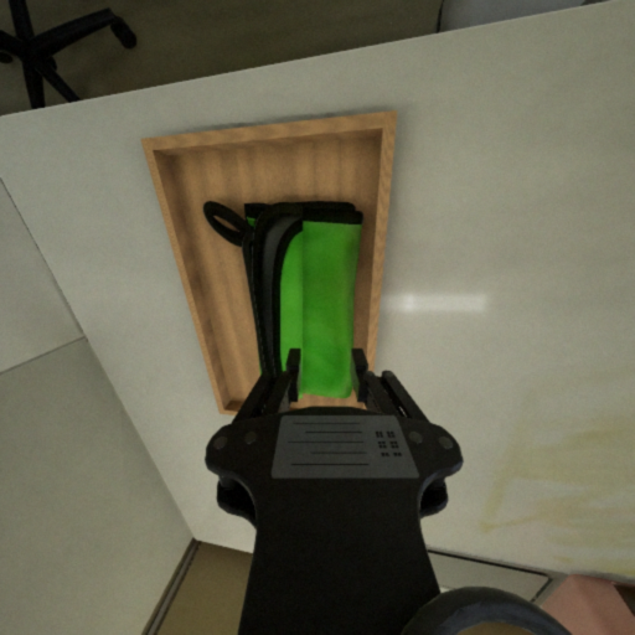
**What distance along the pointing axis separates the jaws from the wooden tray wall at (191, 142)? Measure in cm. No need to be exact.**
8

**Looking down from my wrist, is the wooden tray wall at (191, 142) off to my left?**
yep

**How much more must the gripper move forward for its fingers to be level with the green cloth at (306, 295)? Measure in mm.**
78

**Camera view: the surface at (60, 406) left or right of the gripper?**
left

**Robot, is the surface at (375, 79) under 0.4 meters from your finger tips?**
yep

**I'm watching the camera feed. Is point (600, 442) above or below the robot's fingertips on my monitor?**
below

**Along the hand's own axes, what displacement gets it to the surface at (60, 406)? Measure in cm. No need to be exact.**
left: 34; down: 14; forward: 10

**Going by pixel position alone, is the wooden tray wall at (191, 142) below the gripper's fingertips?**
nope

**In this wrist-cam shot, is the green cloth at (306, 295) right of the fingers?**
nope

